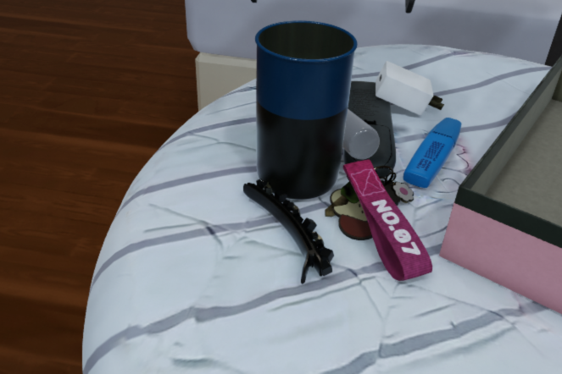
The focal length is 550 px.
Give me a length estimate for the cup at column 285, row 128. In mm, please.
129
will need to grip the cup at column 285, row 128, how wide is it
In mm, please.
63
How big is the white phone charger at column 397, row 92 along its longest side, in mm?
67
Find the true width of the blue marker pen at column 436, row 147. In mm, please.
25
